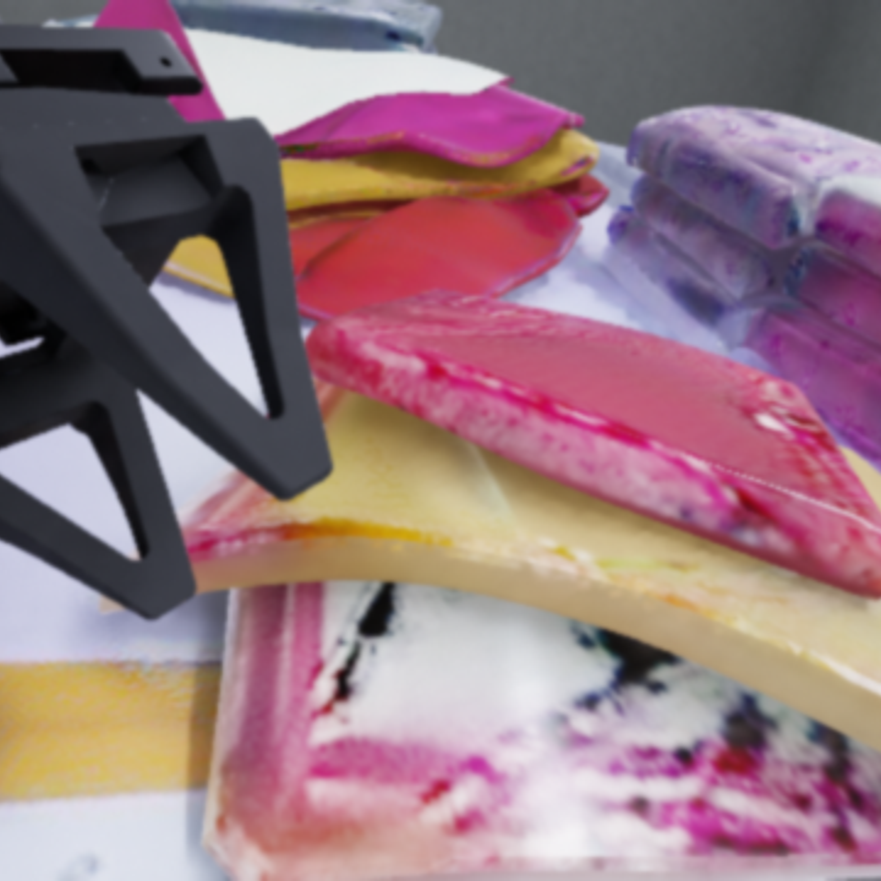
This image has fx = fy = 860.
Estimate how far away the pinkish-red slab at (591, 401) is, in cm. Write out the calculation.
True span: about 20.8 cm
Endpoints: (349, 310), (880, 510)
Span in pixels = sqrt((880 - 349)^2 + (510 - 310)^2) = 567 px
Depth = focal length * true span / span in pixels = 860 * 20.8 / 567 = 31.5 cm
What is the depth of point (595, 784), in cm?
26.7
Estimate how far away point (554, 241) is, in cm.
84.1
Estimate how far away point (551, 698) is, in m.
0.282
